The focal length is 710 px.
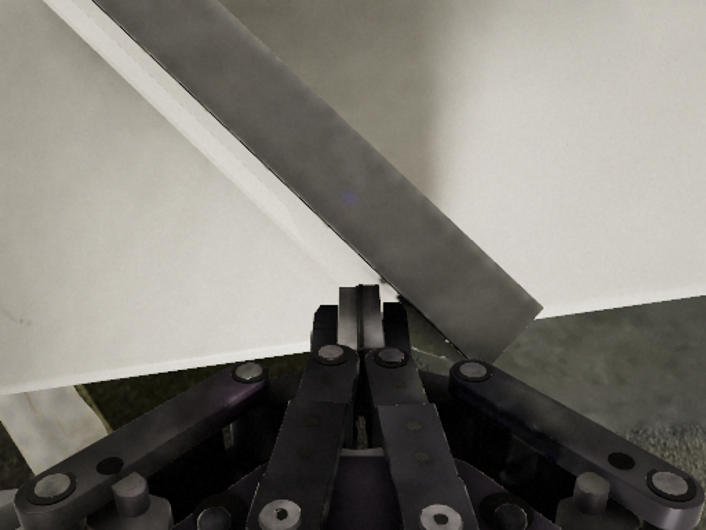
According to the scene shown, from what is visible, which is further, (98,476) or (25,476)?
(25,476)

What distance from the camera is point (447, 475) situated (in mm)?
124

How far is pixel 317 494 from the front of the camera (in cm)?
11.7

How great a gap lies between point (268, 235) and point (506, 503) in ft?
1.094

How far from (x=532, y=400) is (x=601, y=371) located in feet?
4.138

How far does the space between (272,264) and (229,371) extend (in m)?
0.281

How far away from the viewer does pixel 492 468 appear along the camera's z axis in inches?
6.20

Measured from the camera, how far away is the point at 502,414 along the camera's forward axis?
0.489 feet

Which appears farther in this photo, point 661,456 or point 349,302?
point 661,456

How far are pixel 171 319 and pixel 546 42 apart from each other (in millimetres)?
296

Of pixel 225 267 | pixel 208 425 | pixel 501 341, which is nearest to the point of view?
pixel 208 425

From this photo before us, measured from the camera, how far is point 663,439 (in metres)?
1.314

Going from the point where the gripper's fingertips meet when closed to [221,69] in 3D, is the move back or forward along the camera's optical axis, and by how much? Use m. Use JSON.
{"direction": "back", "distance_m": 0.022}

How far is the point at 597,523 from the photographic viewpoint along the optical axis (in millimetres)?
128

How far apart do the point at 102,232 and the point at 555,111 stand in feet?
0.970

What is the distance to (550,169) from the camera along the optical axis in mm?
447

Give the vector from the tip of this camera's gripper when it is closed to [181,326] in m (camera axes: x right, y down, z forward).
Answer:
(-0.108, 0.023, 0.224)

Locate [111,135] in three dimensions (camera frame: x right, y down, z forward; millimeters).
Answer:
(-153, -81, 447)

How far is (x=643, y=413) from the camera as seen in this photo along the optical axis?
4.325ft

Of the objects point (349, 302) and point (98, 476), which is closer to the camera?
point (98, 476)

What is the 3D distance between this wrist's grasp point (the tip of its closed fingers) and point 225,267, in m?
0.242

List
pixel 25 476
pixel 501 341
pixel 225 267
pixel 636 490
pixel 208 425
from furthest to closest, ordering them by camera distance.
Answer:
pixel 25 476, pixel 225 267, pixel 501 341, pixel 208 425, pixel 636 490

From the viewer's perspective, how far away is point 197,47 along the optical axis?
0.625ft

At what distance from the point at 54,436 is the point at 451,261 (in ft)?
4.224

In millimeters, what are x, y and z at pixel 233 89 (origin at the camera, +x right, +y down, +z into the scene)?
(-32, -47, 190)

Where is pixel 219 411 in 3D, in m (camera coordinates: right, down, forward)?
(-0.028, 0.031, 0.149)

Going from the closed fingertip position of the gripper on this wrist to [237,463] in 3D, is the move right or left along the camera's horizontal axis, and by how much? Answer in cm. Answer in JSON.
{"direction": "left", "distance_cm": 2.9}
